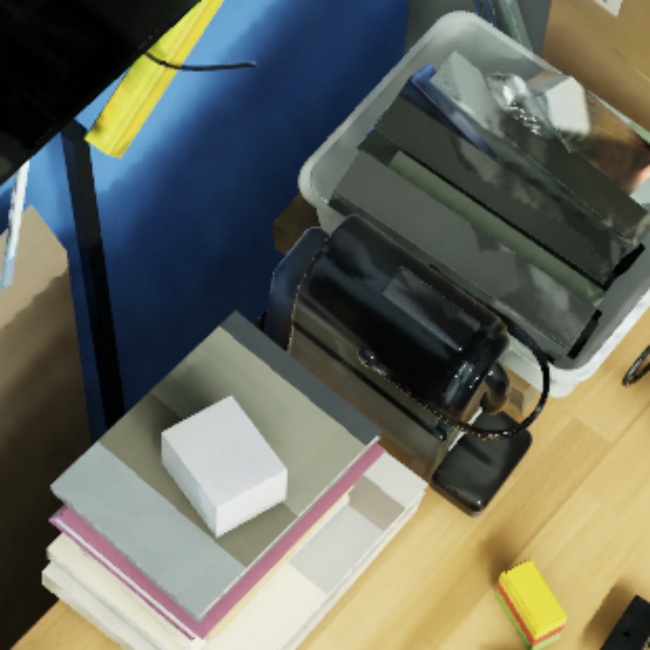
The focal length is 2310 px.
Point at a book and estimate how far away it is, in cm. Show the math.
Location: (114, 470)
Edge pixels: (123, 555), (307, 370)
Apparent size = √((307 − 123)² + (555 − 370)²) = 261 px
Real size ≈ 23.8 cm
Depth = focal length × real size ÷ apparent size = 2310 × 23.8 ÷ 261 = 210.6 cm
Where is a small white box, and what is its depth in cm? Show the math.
Location: (235, 493)
Edge pixels: (188, 417), (259, 513)
Apparent size = √((259 − 188)² + (513 − 417)²) = 119 px
Real size ≈ 10.4 cm
Depth = focal length × real size ÷ apparent size = 2310 × 10.4 ÷ 119 = 201.9 cm
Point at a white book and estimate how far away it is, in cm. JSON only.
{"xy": [250, 642], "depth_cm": 205.3}
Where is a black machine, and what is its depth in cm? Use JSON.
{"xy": [428, 357], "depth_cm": 202.0}
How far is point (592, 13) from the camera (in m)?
2.24
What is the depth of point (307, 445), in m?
2.03
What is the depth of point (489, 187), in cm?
214.8
